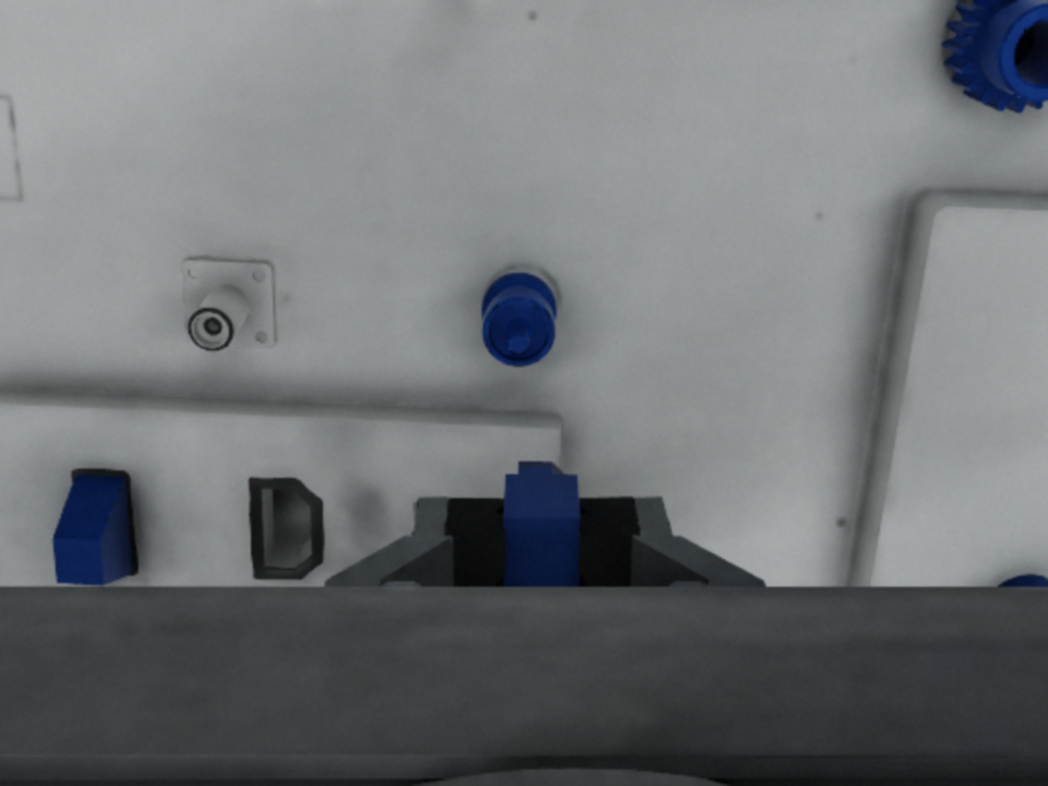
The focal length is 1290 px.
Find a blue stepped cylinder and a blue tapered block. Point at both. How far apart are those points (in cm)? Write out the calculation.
Blue stepped cylinder: at (510, 333), depth ~ 23.7 cm
Blue tapered block: at (80, 552), depth ~ 24.6 cm
Difference across the image ~ 9.2 cm
Depth difference = 24.6 - 23.7 = 0.9 cm
Distance = sqrt(difference across the image**2 + depth difference**2) = sqrt(9.2**2 + 0.9**2) = 9.2 cm
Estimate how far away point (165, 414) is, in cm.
25.3
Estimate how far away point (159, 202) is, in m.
0.245
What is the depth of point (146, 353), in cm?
25.7
